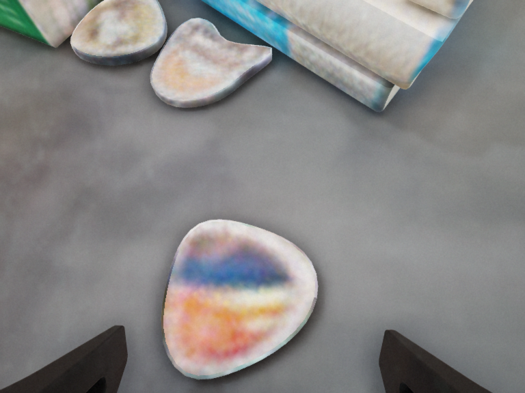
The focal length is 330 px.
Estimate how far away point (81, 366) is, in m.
0.079
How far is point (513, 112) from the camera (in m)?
0.184
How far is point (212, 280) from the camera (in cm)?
13.8
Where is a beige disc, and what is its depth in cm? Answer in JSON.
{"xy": [124, 24], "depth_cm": 20.7}
